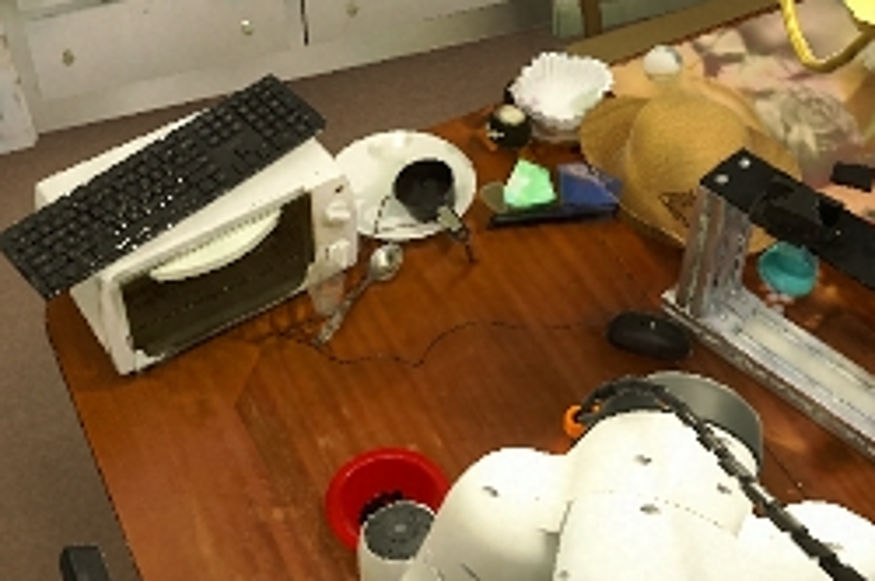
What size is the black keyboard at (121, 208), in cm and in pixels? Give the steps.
Real size ≈ 45.2 cm
Edge pixels: (18, 271), (303, 99)
Size in pixels = √((303 - 18)² + (271 - 99)²) = 333 px
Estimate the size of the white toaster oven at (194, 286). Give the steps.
Real size ≈ 38.7 cm
Edge pixels: (101, 344), (352, 189)
Size in pixels = √((352 - 101)² + (344 - 189)²) = 295 px
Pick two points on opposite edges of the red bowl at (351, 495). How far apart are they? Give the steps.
Real size ≈ 14.8 cm
Edge pixels: (328, 517), (437, 465)
Size in pixels = √((437 - 328)² + (517 - 465)²) = 121 px
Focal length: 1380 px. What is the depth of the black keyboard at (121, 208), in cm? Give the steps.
Distance from the camera = focal length × real size / size in pixels = 1380 × 45.2 / 333 = 187.3 cm
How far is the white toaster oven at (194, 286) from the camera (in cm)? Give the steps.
Distance from the camera = focal length × real size / size in pixels = 1380 × 38.7 / 295 = 181.0 cm
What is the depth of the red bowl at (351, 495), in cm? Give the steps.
Distance from the camera = focal length × real size / size in pixels = 1380 × 14.8 / 121 = 168.8 cm
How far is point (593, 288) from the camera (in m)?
1.882
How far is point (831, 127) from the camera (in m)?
2.028
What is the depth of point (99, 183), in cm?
179.7
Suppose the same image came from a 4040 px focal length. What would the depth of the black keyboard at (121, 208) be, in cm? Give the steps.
Distance from the camera = focal length × real size / size in pixels = 4040 × 45.2 / 333 = 548.4 cm
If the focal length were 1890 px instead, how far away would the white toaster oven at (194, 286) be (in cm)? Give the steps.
Distance from the camera = focal length × real size / size in pixels = 1890 × 38.7 / 295 = 247.9 cm
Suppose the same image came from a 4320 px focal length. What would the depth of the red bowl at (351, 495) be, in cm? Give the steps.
Distance from the camera = focal length × real size / size in pixels = 4320 × 14.8 / 121 = 528.4 cm
